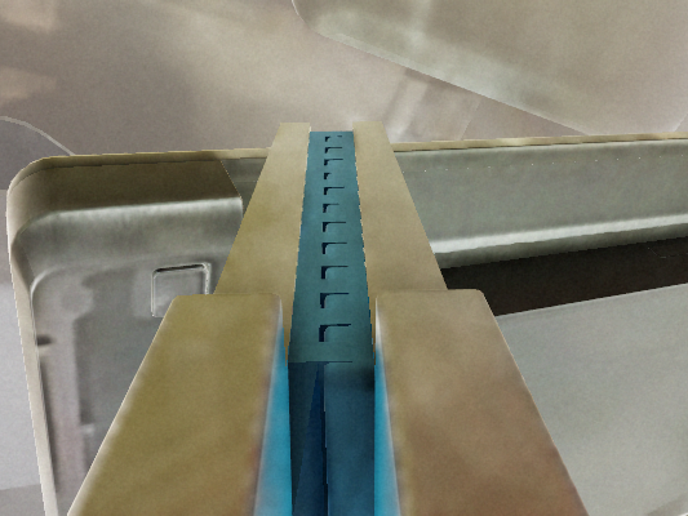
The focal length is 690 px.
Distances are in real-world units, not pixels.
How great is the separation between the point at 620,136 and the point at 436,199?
6.5 cm

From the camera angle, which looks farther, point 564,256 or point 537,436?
point 564,256

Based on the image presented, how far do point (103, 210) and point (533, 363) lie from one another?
0.139 metres

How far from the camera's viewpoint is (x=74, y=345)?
0.139 meters

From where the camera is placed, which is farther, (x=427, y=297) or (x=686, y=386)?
(x=686, y=386)

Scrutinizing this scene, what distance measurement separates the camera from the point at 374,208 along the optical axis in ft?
0.197

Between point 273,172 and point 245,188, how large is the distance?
9.6cm

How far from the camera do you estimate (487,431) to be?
27mm

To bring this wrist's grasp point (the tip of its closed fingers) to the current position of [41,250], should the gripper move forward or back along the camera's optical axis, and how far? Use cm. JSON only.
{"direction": "forward", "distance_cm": 4.0}

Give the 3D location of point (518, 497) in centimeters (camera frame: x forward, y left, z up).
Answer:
(2.4, -0.6, -0.8)

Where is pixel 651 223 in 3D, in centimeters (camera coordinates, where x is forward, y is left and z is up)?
(23.6, -10.7, 1.2)

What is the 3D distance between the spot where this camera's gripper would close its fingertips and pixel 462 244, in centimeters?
12.3

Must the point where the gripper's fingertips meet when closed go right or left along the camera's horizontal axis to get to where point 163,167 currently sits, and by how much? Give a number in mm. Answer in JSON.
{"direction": "left", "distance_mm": 37}

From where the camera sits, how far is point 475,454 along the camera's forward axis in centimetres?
2.6

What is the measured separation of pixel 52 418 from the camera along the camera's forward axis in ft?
0.486

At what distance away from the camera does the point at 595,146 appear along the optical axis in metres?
0.201

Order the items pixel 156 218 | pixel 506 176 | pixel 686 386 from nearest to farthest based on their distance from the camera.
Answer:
pixel 156 218 → pixel 506 176 → pixel 686 386

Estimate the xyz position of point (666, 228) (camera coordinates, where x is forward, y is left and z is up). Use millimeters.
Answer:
(242, -115, 10)

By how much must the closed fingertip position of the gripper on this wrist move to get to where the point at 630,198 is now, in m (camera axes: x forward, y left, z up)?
(0.137, -0.095, 0.011)

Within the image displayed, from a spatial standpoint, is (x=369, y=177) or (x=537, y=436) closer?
(x=537, y=436)

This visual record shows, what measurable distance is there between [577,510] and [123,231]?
0.120m

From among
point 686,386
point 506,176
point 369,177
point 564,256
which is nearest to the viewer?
point 369,177

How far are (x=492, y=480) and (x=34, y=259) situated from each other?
0.120m

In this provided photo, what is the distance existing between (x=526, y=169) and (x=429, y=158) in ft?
0.115

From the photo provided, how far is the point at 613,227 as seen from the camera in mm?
229

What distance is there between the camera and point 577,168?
0.672 ft

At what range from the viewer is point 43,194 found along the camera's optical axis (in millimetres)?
132
